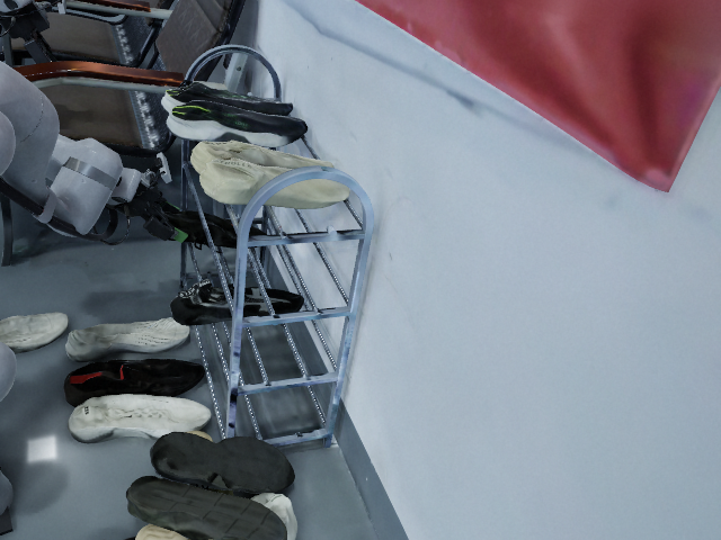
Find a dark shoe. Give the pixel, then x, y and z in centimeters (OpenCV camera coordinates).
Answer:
(239, 515), at (-19.9, 40.5, 104.0)

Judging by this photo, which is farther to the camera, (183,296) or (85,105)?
(85,105)

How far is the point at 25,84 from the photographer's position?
0.884 m

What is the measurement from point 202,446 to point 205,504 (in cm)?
11.0

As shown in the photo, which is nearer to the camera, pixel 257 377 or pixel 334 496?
pixel 334 496

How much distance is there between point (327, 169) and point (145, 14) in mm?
1382

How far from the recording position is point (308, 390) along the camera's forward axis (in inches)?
55.76

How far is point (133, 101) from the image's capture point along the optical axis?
1899 mm

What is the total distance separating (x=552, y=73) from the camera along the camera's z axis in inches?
24.24

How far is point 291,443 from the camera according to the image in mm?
1287

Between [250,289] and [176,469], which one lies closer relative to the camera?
[176,469]

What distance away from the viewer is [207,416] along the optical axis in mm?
1275

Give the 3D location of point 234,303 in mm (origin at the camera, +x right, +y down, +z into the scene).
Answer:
(-199, 53, 999)

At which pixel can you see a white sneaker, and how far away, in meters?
[134, 338], 1.404 meters

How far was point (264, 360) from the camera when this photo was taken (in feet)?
4.836

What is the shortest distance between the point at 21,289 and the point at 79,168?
1.886 ft

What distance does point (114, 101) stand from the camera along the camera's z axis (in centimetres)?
181.2

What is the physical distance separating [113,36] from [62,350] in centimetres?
142.5

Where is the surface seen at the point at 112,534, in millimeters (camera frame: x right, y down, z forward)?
(-421, 449, 1069)

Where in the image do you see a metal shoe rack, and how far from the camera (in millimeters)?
(281, 183), 895 millimeters
